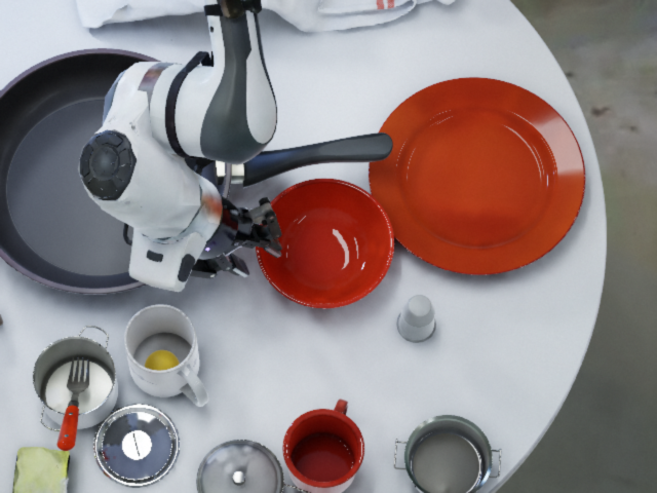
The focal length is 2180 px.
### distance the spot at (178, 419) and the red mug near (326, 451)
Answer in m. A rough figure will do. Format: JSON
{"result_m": 0.2}

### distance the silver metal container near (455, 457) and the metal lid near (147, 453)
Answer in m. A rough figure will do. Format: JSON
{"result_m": 0.4}

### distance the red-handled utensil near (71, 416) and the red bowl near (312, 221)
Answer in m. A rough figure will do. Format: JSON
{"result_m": 0.4}

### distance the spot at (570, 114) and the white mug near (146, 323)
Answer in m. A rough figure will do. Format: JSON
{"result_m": 0.6}

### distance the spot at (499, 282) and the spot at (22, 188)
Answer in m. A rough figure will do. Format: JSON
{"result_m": 0.6}

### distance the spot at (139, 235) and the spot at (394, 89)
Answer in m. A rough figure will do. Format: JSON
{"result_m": 0.5}

